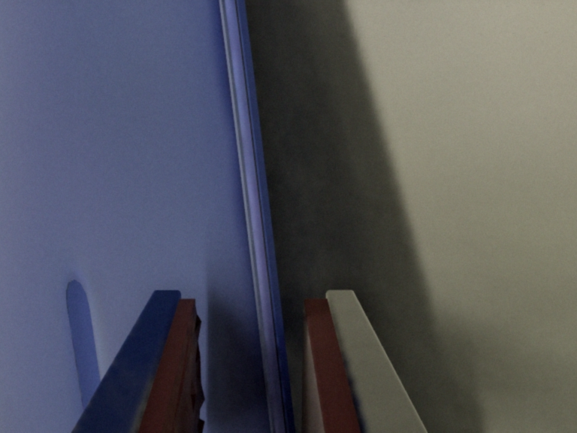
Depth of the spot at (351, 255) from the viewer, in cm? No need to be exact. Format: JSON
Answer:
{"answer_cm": 10}
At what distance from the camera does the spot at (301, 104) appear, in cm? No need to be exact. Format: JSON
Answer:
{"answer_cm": 10}
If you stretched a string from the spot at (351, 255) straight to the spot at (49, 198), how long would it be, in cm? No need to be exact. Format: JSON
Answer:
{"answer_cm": 6}
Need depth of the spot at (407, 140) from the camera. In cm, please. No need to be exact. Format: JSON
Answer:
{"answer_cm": 9}
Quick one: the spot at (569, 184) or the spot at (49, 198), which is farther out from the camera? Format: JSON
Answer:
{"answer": "spot at (49, 198)"}
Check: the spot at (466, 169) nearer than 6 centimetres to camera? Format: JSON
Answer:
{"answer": false}
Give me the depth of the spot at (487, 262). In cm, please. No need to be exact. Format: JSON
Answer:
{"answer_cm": 9}
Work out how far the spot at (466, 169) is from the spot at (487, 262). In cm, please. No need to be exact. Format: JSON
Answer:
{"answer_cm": 1}
